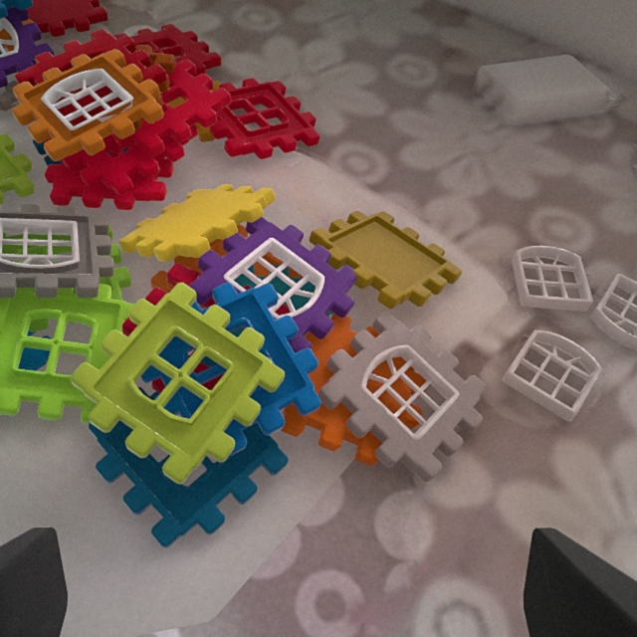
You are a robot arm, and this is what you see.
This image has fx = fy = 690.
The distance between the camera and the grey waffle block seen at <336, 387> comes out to 0.243 m.
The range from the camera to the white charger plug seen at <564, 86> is 0.384 m.
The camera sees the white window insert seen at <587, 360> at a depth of 0.278 m.
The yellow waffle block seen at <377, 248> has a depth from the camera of 0.299 m.
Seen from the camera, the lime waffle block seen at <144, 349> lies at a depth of 0.228 m.
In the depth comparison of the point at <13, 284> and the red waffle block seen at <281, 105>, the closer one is the point at <13, 284>.
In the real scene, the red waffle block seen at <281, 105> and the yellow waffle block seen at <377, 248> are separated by 0.113 m, point to point.
